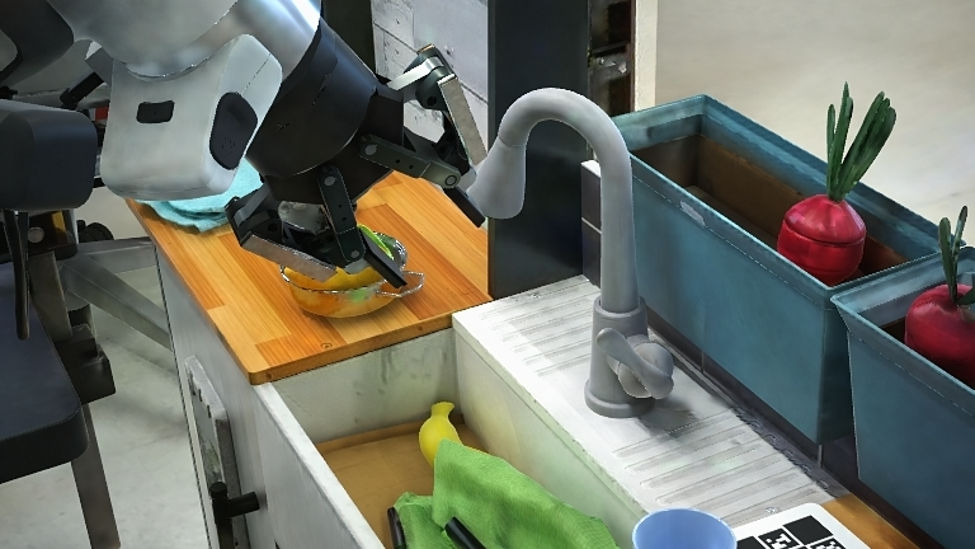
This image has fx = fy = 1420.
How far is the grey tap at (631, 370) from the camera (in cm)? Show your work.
Real size ~ 3.3 cm
Edges: (624, 391), (641, 343)
Size in the image = sqrt((641 - 624)**2 + (391 - 343)**2) = 51 px
Depth = focal length * real size / size in the image = 1420 * 3.3 / 51 = 91.9 cm
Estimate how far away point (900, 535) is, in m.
0.84
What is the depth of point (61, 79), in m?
1.72
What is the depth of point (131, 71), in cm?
62.9
